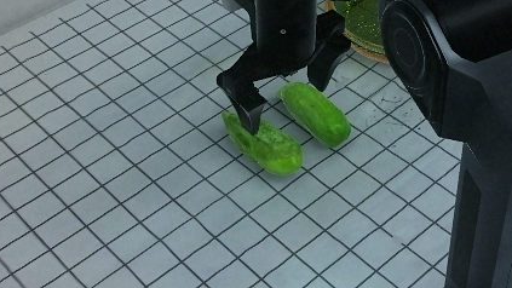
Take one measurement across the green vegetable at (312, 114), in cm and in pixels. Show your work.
Physical size ≈ 4.6 cm
Endpoints: (302, 125), (327, 98)
Size in pixels = √((327 − 302)² + (125 − 98)²) = 37 px
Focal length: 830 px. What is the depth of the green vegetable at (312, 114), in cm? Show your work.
Distance from the camera = focal length × physical size ÷ size in pixels = 830 × 4.6 ÷ 37 = 103.2 cm
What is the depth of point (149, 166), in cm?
100.5
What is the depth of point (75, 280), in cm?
89.0
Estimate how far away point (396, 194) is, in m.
0.96
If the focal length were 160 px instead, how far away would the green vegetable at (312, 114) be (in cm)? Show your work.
Distance from the camera = focal length × physical size ÷ size in pixels = 160 × 4.6 ÷ 37 = 19.9 cm
